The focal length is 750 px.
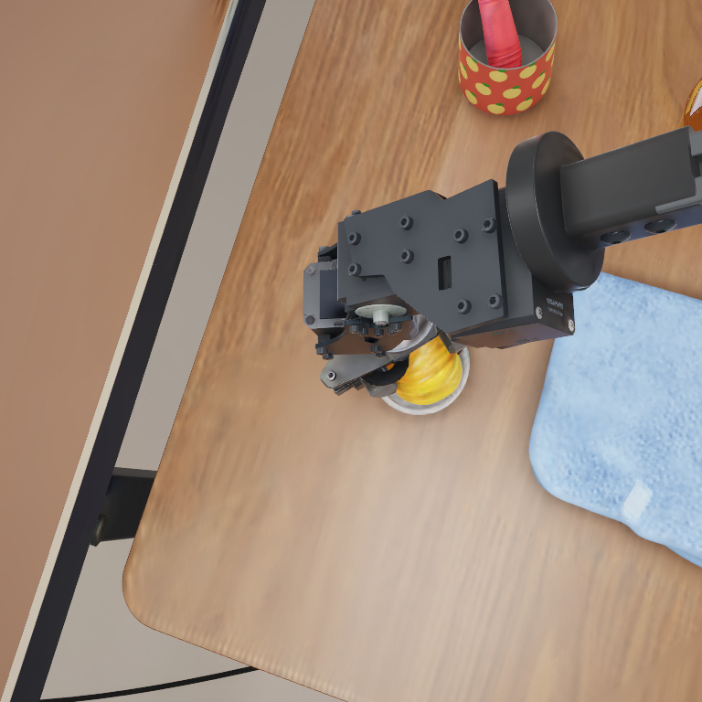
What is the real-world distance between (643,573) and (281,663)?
228 millimetres

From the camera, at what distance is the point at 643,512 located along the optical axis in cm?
43.8

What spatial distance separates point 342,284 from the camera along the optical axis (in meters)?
0.279

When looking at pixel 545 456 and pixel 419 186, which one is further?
pixel 419 186

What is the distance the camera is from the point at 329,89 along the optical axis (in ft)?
1.766

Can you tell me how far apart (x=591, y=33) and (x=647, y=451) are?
0.941 feet

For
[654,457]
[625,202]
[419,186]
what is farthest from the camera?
[419,186]

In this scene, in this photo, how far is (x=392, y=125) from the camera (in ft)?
1.721

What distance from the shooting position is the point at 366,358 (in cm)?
39.2

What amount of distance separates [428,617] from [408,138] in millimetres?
318

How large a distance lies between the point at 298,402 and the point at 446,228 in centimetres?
27.0

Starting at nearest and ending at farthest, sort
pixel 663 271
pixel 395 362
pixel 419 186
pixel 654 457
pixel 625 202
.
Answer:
pixel 625 202, pixel 395 362, pixel 654 457, pixel 663 271, pixel 419 186

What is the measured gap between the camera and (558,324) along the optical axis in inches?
9.25

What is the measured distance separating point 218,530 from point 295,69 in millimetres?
333

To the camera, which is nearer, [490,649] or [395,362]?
[395,362]

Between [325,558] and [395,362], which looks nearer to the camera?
[395,362]

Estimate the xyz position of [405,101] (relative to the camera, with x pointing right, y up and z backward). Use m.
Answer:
(0.038, 0.177, -0.526)

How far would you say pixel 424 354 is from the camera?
16.96 inches

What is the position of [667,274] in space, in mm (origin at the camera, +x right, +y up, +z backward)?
(201, 48, -473)

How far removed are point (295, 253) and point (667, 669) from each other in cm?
34.6

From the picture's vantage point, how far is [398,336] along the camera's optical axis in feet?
0.998

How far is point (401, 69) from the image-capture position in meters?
0.532

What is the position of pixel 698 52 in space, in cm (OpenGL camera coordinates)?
(23.2, 19.9, -49.7)
